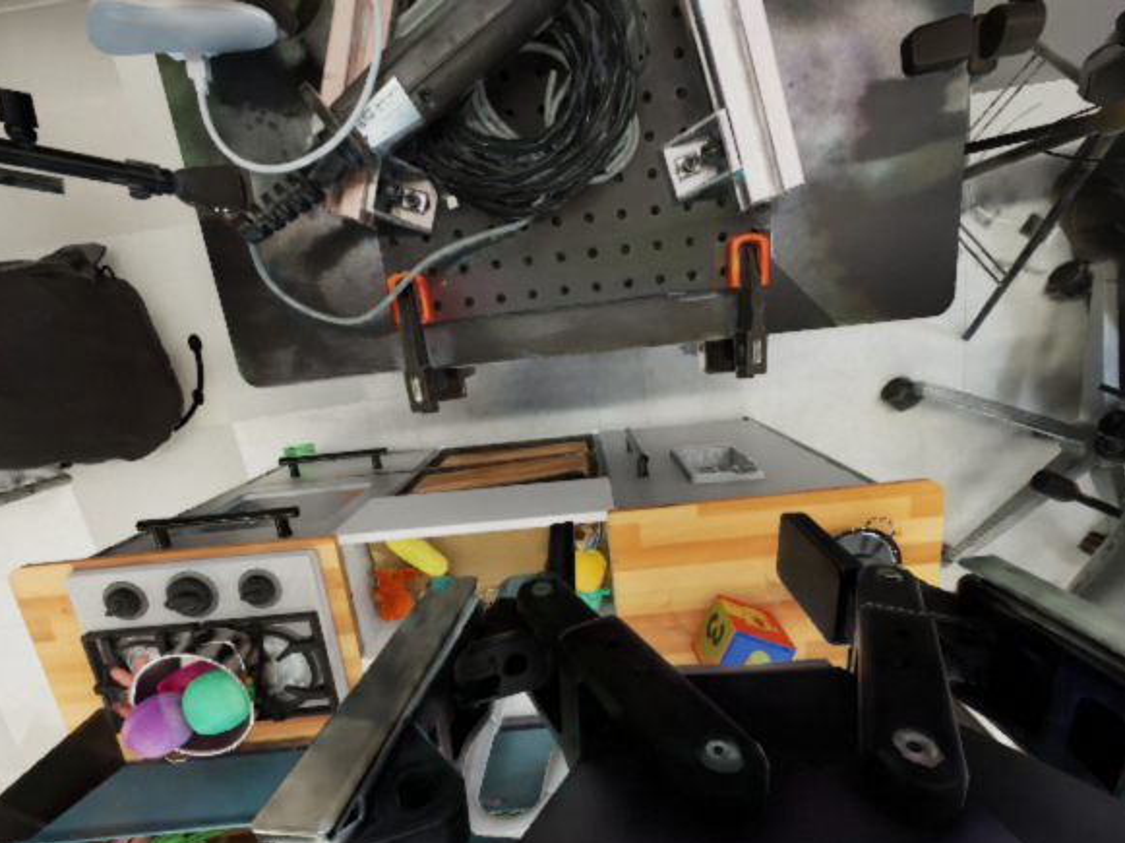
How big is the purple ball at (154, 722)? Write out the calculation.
Real span ~ 6.0 cm
Edges: (143, 699), (169, 751)
Span in the image = sqrt((169 - 143)**2 + (751 - 699)**2) = 58 px
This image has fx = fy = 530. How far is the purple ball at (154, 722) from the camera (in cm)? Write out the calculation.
Distance from the camera = focal length * real span / span in the image = 530 * 6.0 / 58 = 54.8 cm
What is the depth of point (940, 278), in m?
0.437
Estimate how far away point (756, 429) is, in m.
1.043
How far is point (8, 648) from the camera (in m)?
1.305
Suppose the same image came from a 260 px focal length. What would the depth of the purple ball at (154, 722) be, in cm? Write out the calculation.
Distance from the camera = focal length * real span / span in the image = 260 * 6.0 / 58 = 26.9 cm
